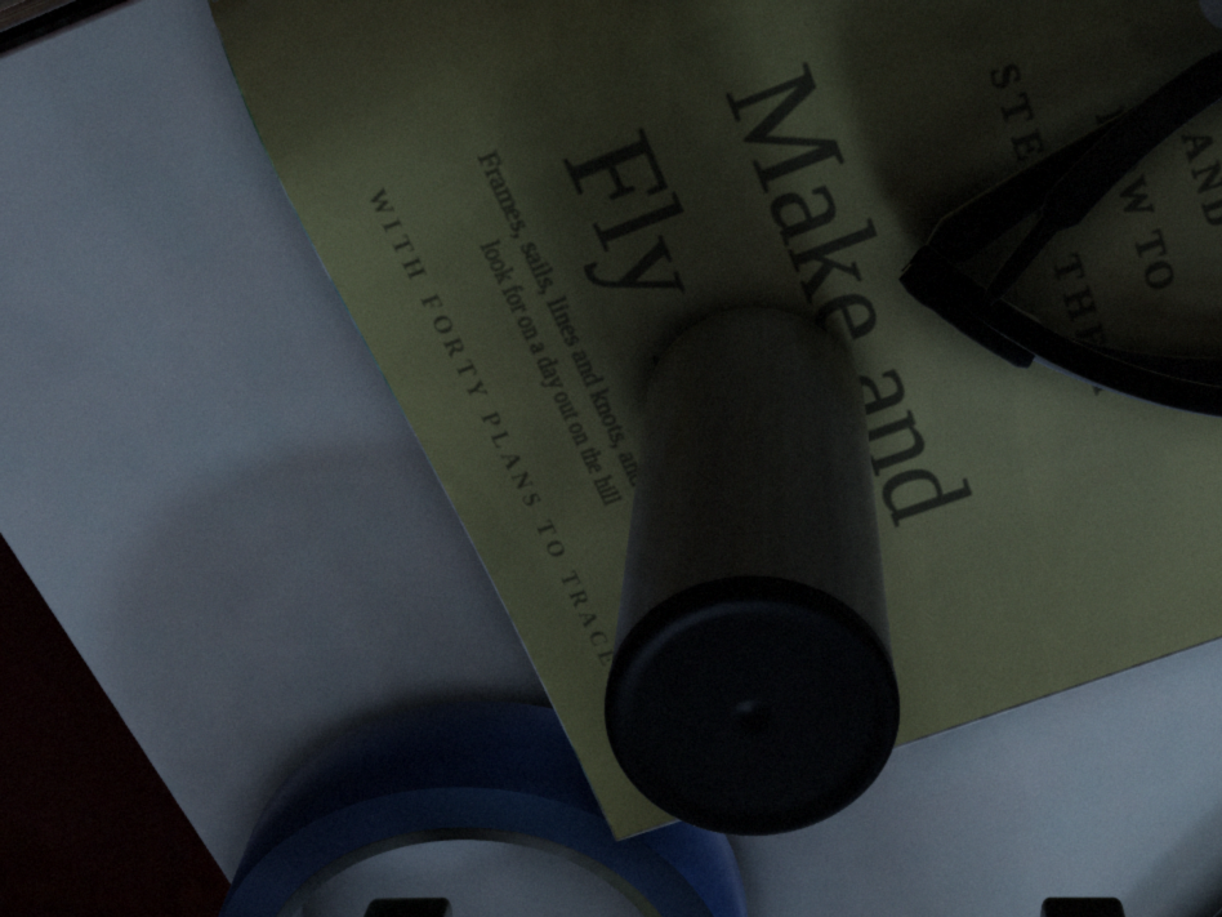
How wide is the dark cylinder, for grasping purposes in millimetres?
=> 29 millimetres.
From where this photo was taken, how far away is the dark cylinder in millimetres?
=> 207 millimetres.
